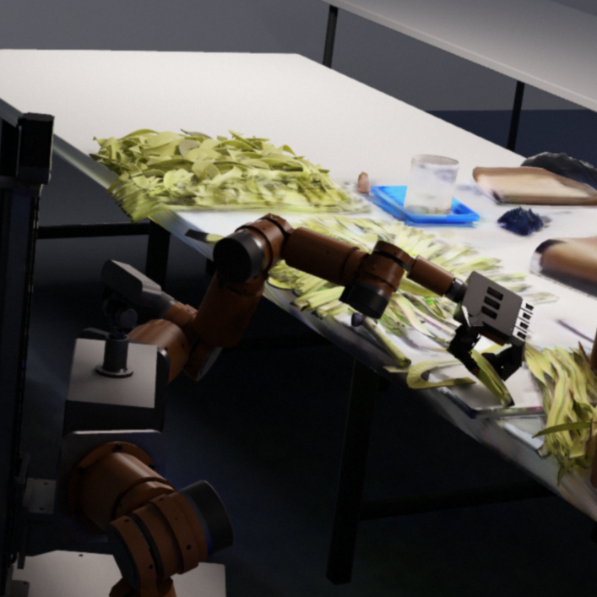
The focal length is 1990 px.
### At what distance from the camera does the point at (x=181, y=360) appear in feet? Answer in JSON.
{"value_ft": 13.5}

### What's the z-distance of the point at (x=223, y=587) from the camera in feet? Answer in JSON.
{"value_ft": 13.2}

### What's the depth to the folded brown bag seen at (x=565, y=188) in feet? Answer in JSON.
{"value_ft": 18.5}

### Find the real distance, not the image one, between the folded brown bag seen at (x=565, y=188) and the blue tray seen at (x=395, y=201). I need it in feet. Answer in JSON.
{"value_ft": 1.8}

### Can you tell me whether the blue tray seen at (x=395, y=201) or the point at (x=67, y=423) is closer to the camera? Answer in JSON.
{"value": "point at (x=67, y=423)"}

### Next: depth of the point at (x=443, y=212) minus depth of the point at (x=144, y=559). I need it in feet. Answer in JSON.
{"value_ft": 6.9}

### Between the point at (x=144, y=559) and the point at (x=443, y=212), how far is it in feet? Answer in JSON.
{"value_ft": 7.5}

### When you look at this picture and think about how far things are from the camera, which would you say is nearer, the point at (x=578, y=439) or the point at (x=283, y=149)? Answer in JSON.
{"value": "point at (x=578, y=439)"}

